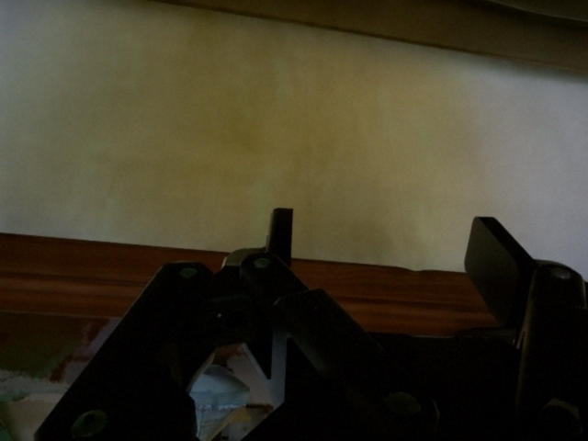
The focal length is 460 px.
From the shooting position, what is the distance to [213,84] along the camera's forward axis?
0.455 meters

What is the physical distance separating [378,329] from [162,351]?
20.4 cm

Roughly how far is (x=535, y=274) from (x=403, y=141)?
355 millimetres

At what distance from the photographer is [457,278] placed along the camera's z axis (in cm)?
29.3

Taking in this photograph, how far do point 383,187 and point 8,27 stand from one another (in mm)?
390

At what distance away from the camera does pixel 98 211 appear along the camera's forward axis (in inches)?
14.01

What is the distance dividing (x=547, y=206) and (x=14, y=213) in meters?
0.464

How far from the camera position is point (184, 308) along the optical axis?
104 millimetres

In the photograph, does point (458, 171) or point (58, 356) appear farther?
point (458, 171)

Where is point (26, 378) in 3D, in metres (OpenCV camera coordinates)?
(-0.208, 0.123, 0.361)

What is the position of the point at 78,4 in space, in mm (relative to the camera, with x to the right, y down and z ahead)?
(-225, -226, 484)

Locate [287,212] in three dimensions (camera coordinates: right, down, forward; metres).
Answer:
(-0.002, -0.003, 0.157)

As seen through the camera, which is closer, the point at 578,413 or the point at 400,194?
the point at 578,413

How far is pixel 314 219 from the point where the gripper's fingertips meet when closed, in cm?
21.7

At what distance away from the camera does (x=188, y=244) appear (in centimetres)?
35.5

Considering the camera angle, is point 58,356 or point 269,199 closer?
point 58,356

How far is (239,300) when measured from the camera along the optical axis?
117 millimetres

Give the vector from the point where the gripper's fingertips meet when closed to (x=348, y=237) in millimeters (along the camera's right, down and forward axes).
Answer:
(14, 11, 213)

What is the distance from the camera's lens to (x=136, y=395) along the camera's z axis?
0.257 feet

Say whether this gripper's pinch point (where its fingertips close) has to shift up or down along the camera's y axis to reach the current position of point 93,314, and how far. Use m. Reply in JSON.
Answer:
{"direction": "down", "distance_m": 0.048}

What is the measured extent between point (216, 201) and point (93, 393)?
30.7cm

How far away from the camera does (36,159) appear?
0.371m

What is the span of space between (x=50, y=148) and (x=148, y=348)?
13.64 inches

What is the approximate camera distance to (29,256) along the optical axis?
0.250 meters

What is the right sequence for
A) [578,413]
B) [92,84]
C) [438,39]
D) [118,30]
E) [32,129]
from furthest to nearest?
[438,39] → [118,30] → [92,84] → [32,129] → [578,413]

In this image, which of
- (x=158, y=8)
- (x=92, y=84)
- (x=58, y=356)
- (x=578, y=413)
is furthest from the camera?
(x=158, y=8)

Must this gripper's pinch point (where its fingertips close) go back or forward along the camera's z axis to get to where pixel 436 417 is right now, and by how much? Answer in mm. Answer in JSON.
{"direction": "back", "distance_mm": 100}
